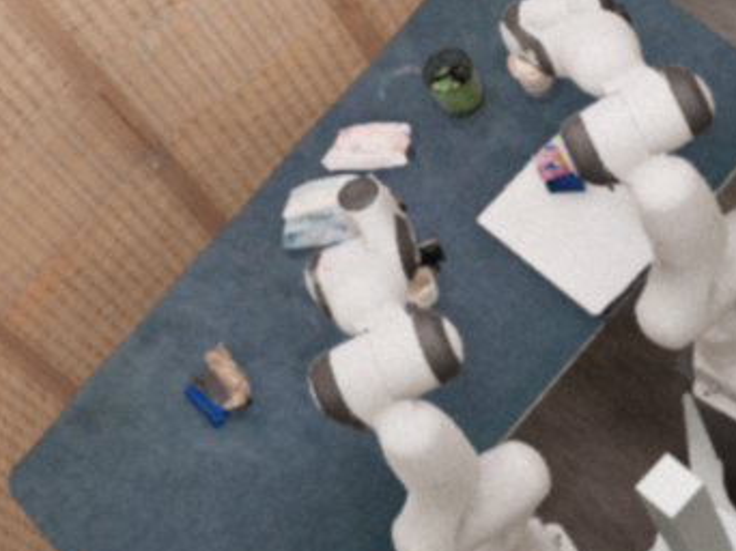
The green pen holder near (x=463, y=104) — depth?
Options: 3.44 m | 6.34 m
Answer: 3.44 m
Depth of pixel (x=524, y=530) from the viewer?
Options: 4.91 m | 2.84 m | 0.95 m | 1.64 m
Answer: 2.84 m
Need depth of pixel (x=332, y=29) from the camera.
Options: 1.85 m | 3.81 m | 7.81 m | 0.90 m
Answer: 3.81 m
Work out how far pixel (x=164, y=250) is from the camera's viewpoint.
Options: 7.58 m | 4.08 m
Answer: 4.08 m
